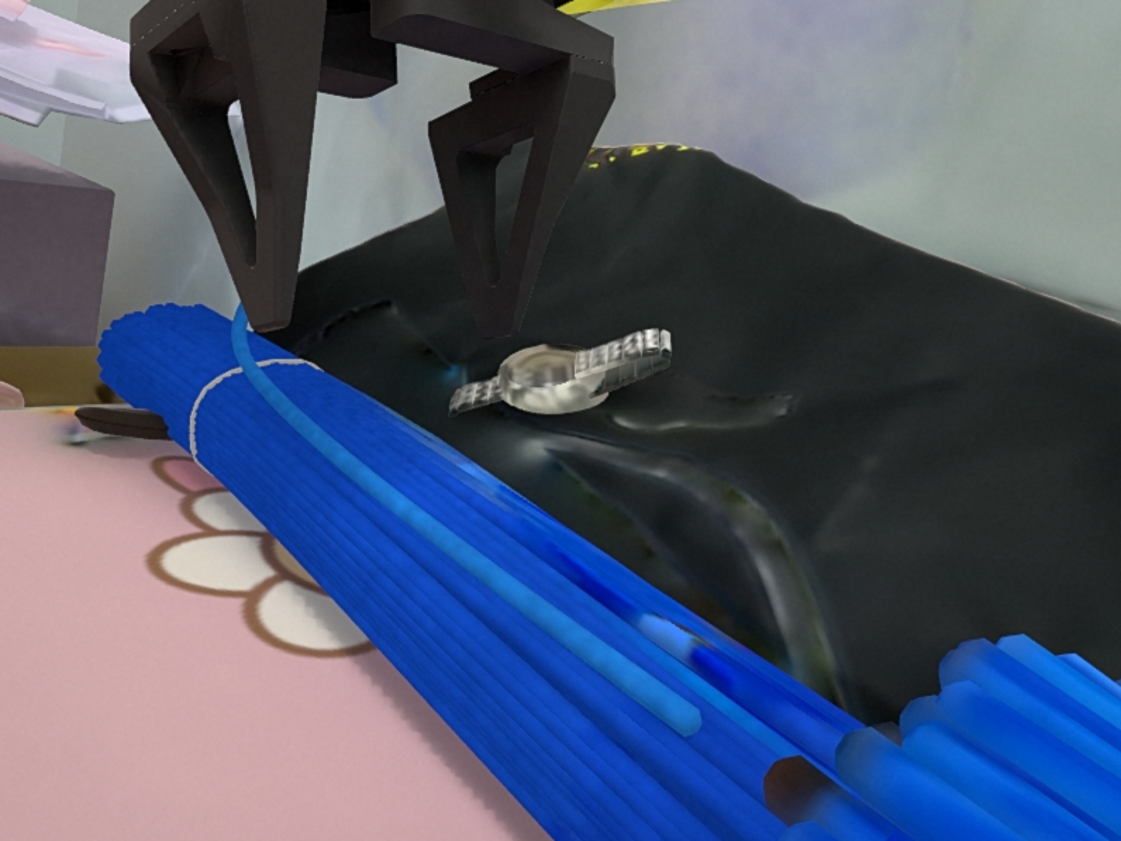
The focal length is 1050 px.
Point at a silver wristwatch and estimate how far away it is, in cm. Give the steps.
Pixel: (537, 390)
Edges: (455, 392), (670, 362)
Apparent size = sqrt((670 - 455)^2 + (392 - 362)^2) = 217 px
Physical size ≈ 7.5 cm
Depth = focal length * physical size / apparent size = 1050 * 7.5 / 217 = 36.3 cm
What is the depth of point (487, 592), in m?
0.23
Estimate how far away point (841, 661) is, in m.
0.25
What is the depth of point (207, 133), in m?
0.26
